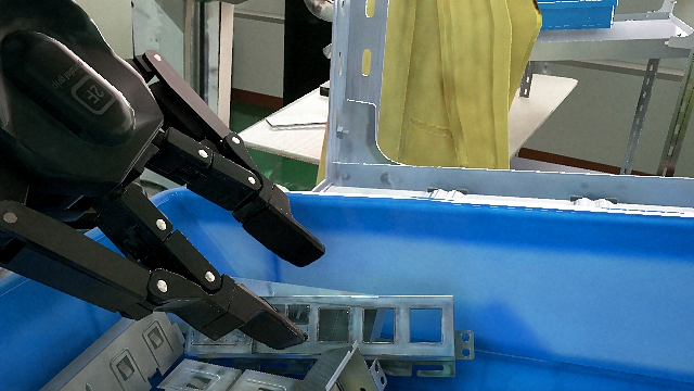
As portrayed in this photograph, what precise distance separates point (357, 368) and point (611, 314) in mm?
114

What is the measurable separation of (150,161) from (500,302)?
0.559 ft

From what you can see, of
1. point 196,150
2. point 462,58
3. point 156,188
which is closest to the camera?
point 196,150

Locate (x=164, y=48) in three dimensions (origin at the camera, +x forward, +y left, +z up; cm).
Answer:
(185.0, 57.9, 46.6)

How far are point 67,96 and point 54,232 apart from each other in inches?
1.97

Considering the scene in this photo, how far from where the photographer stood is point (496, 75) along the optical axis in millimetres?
904

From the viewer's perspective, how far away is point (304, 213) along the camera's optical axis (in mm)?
298

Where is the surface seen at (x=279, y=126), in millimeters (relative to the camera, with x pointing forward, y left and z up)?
(1805, 210, 213)

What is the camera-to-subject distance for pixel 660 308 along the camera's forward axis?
0.813ft

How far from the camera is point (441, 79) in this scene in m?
0.963

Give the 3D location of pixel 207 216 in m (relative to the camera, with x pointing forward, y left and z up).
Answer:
(0.319, 0.076, -0.012)

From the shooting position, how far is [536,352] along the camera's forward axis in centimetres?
27.5

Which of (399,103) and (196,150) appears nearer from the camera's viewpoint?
(196,150)

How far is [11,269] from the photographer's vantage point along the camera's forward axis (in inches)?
7.29

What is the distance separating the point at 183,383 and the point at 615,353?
19.1cm

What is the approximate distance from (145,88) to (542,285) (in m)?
0.193

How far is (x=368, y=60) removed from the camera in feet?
3.185

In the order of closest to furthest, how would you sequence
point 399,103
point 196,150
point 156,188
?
point 196,150
point 399,103
point 156,188

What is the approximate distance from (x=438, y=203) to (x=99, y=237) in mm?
158

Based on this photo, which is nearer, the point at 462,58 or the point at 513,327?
the point at 513,327

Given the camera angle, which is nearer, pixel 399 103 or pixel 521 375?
pixel 521 375

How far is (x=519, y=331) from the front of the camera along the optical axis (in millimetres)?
275

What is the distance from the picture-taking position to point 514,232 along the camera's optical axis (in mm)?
261
